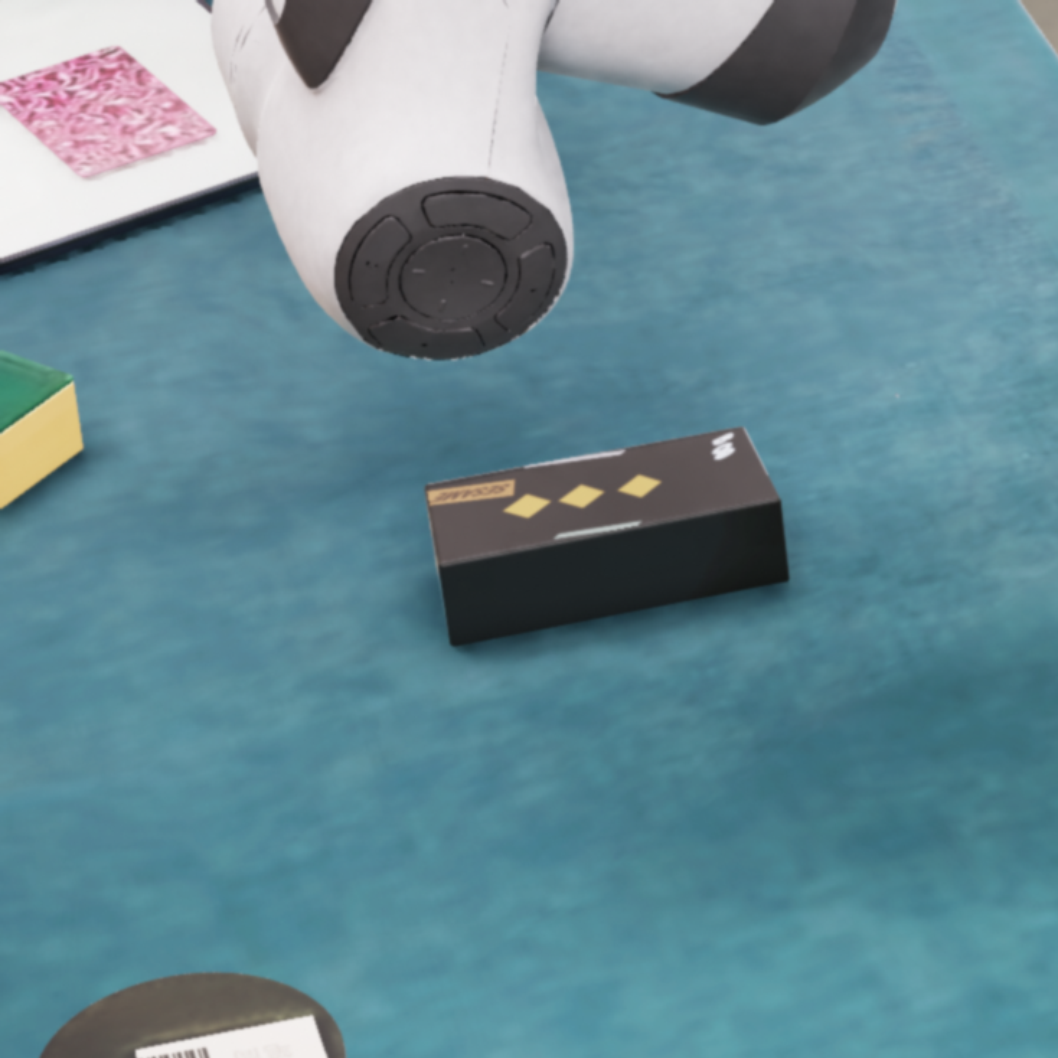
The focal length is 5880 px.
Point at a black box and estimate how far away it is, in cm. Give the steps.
Pixel: (496, 571)
Edges: (437, 566), (781, 502)
Apparent size = sqrt((781 - 437)^2 + (566 - 502)^2) = 350 px
True size: about 11.3 cm
Depth = focal length * true size / apparent size = 5880 * 11.3 / 350 = 189.8 cm
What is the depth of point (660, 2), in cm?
172.2
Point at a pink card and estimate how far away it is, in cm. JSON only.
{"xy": [81, 100], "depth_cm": 221.2}
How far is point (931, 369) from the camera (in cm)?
202.3
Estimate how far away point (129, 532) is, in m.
1.97
